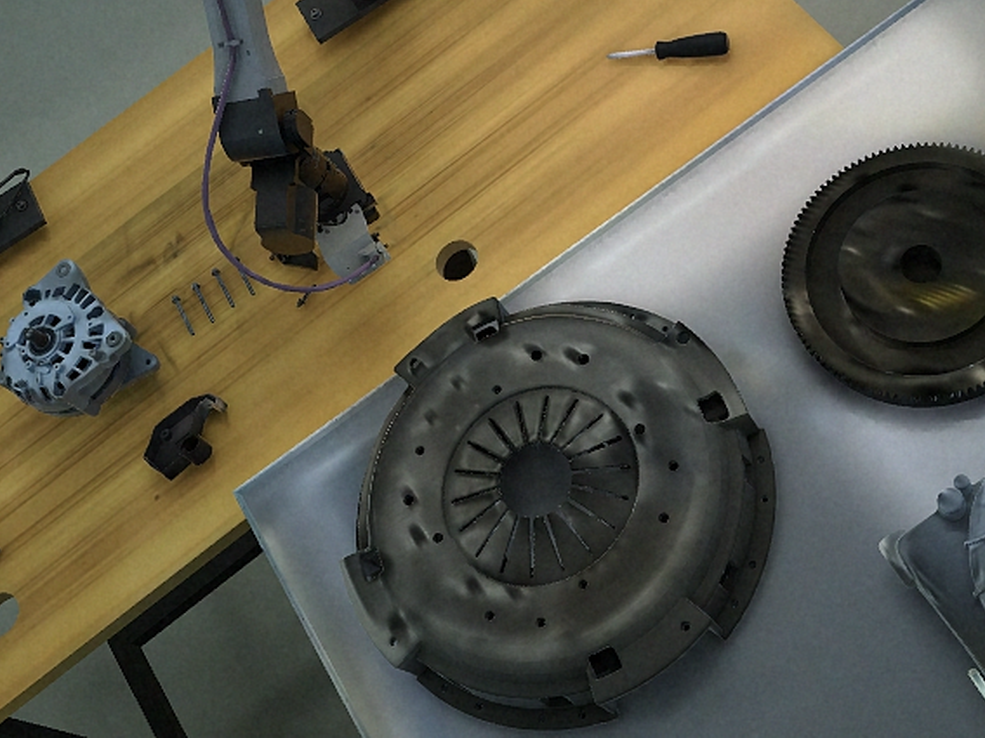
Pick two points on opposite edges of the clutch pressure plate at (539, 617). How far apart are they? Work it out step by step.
True span ≈ 42.7 cm
Edge pixels: (506, 727), (624, 306)
Span in the image = √((624 − 506)² + (727 − 306)²) = 437 px
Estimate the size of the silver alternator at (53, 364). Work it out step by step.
True span ≈ 14.6 cm
Edge pixels: (18, 397), (111, 312)
Span in the image = √((111 − 18)² + (397 − 312)²) = 126 px
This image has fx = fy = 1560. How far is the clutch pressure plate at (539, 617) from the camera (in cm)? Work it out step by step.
Depth = focal length × true span / span in the image = 1560 × 42.7 / 437 = 152.4 cm
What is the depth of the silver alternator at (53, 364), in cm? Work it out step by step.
Depth = focal length × true span / span in the image = 1560 × 14.6 / 126 = 180.8 cm
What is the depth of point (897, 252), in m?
1.559
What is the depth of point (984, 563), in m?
1.351
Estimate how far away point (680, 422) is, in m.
1.503
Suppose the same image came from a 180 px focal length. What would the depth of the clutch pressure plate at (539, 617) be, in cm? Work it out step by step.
Depth = focal length × true span / span in the image = 180 × 42.7 / 437 = 17.6 cm
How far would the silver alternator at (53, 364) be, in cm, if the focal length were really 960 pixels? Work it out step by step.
Depth = focal length × true span / span in the image = 960 × 14.6 / 126 = 111.2 cm
